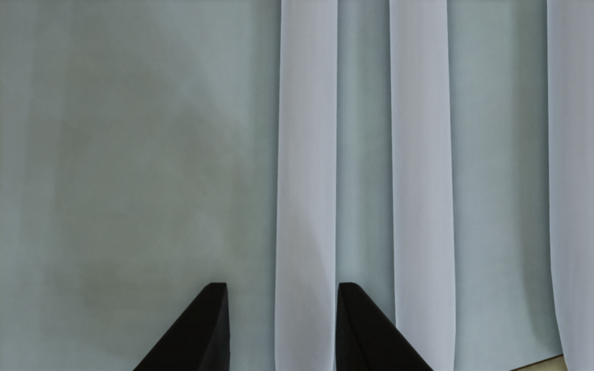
remaining stroke from fingertips to the white pen @ (301, 226) (millimetres) = 12
point (438, 253) L/R of the gripper = right
range to point (96, 246) from gripper tips (millimetres) = 39
